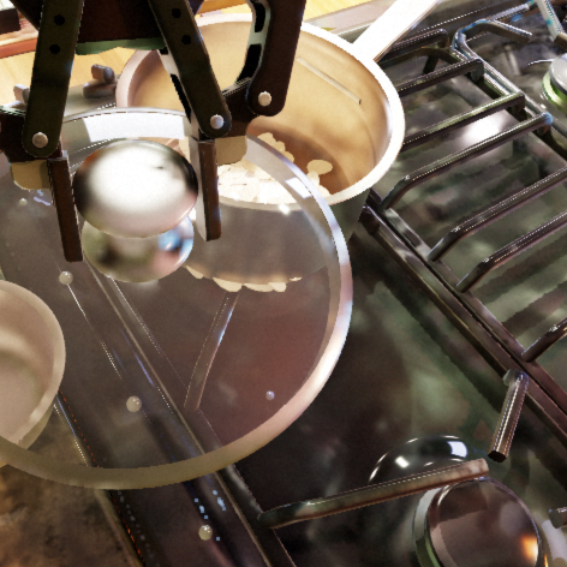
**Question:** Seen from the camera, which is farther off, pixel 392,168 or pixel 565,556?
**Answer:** Pixel 392,168

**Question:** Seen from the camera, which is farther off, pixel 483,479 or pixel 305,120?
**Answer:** Pixel 305,120

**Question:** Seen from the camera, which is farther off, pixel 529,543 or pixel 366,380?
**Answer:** Pixel 366,380

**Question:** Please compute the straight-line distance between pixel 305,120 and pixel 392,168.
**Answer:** Around 13.1 cm

